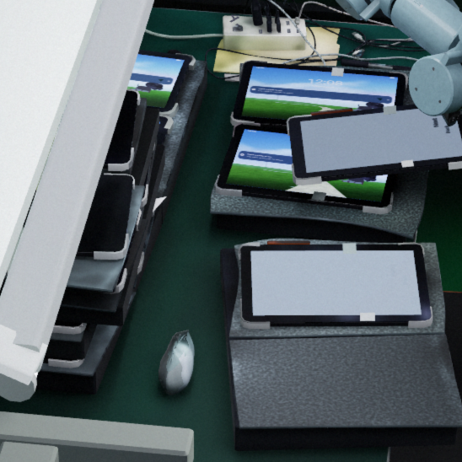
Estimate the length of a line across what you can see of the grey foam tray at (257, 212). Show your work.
Actual size ≈ 28.4 cm
Edges: (216, 219), (424, 205)
Size in pixels = √((424 − 216)² + (219 − 205)²) = 208 px
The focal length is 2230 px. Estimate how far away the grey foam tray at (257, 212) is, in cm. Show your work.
Depth = focal length × actual size / size in pixels = 2230 × 28.4 / 208 = 304.5 cm
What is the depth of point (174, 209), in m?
3.103
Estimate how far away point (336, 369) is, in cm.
276.7
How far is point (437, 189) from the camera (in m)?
4.448
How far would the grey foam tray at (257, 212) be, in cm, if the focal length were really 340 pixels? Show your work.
Depth = focal length × actual size / size in pixels = 340 × 28.4 / 208 = 46.4 cm
